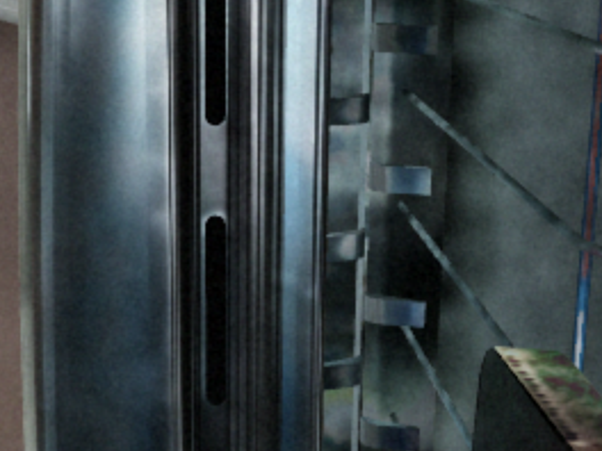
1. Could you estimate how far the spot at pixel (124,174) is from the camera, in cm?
The camera is 15.2 cm from the spot at pixel (124,174).
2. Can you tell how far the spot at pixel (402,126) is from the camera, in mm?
Estimated at 305 mm.
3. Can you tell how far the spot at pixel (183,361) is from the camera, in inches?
About 6.2 in.
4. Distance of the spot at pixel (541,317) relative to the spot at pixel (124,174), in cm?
Close to 9.9 cm.
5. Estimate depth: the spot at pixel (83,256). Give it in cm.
Close to 15.5 cm.
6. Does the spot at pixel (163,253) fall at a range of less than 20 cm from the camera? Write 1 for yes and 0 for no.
1
